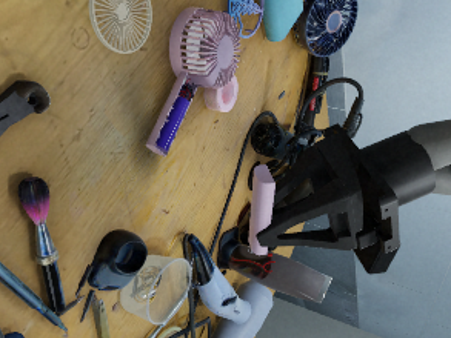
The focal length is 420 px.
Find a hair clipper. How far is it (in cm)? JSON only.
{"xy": [300, 280], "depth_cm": 52.8}
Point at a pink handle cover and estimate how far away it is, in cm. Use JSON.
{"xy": [262, 195], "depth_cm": 30.6}
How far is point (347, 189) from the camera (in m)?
0.302
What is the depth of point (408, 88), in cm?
77.2
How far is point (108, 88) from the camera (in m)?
0.324
